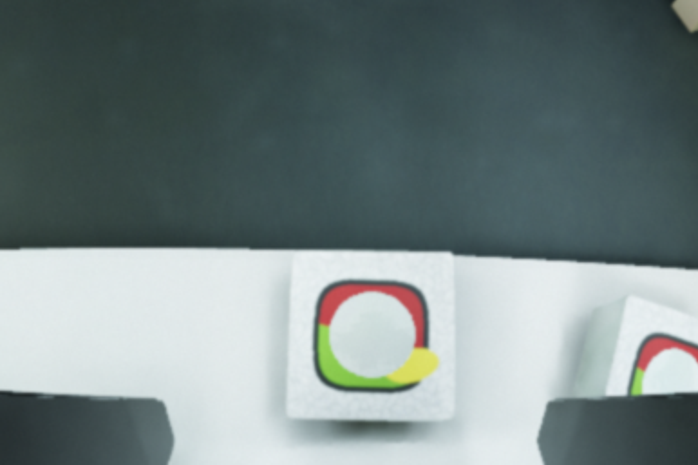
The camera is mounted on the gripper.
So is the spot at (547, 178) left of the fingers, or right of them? Right
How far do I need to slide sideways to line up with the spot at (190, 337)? Left by 4.3 centimeters
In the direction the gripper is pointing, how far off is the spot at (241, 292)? 4.5 centimeters
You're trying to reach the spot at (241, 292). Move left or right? Left
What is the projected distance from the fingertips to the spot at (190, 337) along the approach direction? 3.8 centimeters
